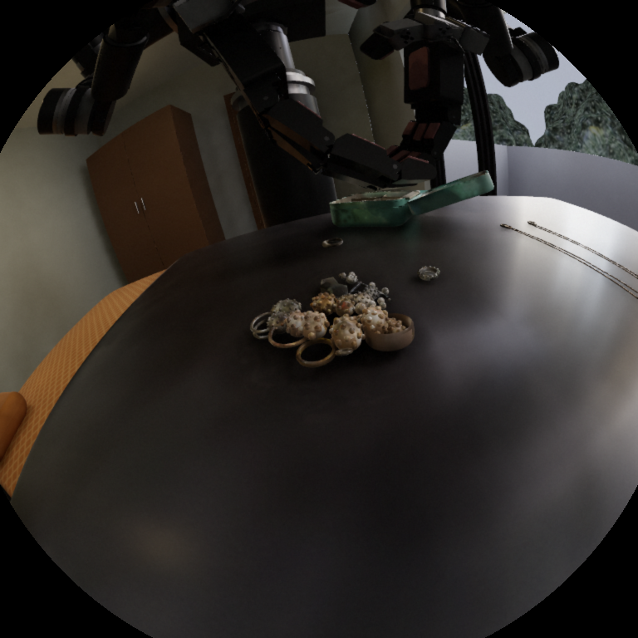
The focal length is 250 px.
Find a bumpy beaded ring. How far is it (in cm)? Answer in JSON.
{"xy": [315, 324], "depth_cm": 10.2}
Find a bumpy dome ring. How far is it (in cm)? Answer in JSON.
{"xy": [277, 319], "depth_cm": 11.6}
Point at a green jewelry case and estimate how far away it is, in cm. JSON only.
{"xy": [360, 209], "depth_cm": 25.3}
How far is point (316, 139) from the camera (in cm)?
15.4
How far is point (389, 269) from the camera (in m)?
0.163
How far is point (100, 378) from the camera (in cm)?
12.1
